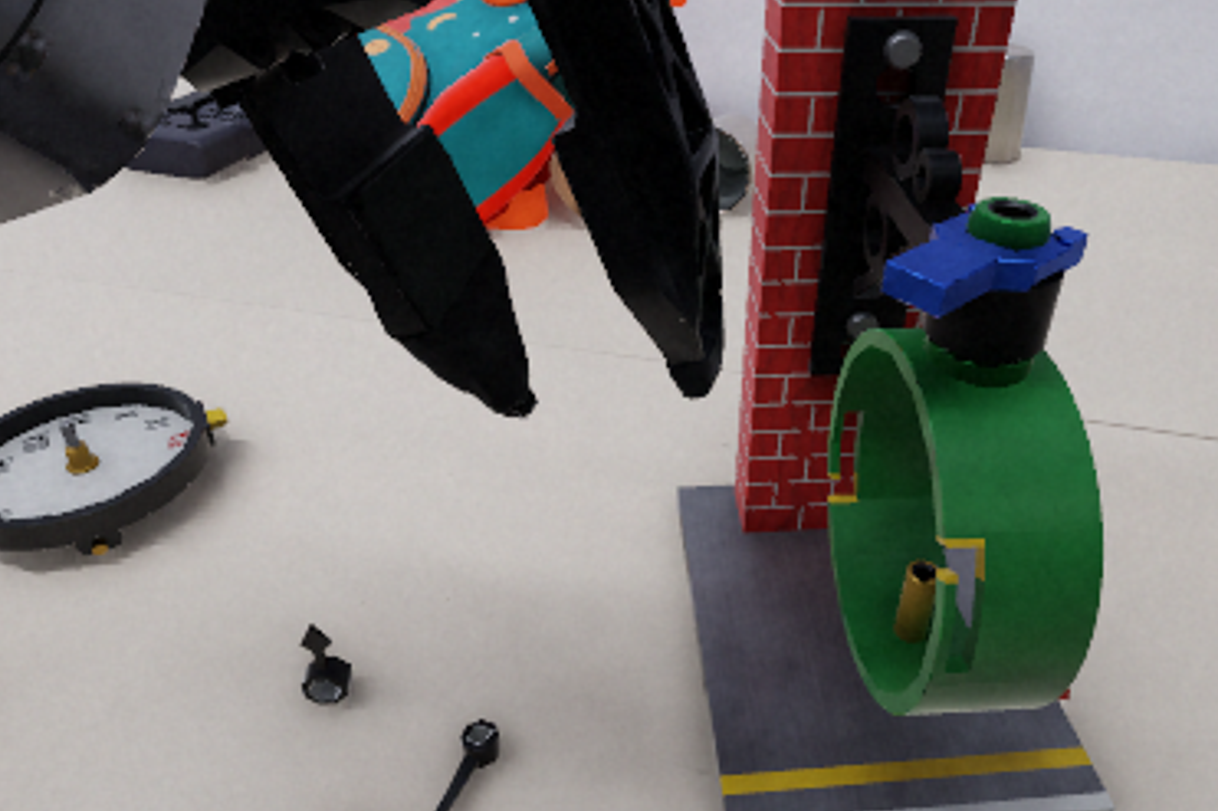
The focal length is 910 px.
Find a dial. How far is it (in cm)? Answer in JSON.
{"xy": [80, 487], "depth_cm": 36.6}
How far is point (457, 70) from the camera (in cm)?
58.1
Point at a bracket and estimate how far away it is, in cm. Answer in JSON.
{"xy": [878, 198], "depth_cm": 25.7}
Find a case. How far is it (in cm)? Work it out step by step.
Position in the image: (1039, 520)
Edge pixels: (965, 357), (965, 711)
Size in pixels = 711 - 357 = 354 px
Physical size ~ 8.0 cm
Depth = focal length * physical size / size in pixels = 910 * 8.0 / 354 = 20.6 cm
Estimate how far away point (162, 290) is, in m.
0.54
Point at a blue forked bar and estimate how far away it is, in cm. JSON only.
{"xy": [907, 277], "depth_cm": 17.5}
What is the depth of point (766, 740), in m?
0.28
